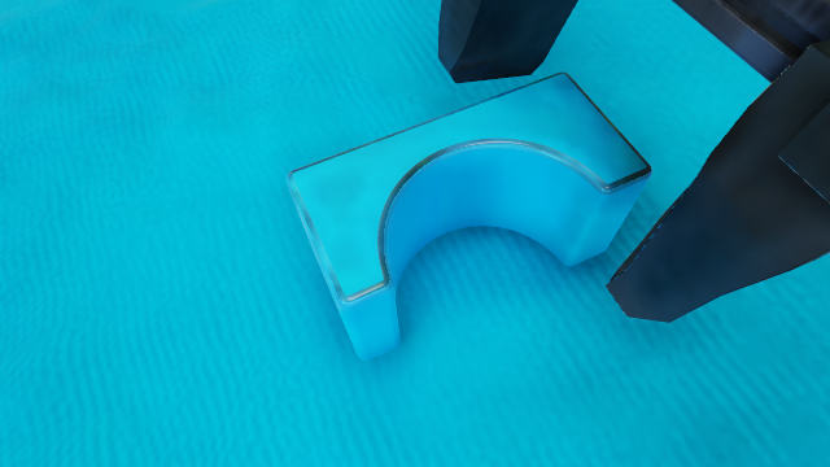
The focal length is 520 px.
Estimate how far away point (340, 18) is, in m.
0.163
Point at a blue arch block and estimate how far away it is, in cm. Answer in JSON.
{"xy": [501, 179], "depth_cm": 10.7}
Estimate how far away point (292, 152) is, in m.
0.135
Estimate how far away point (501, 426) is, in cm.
10.0
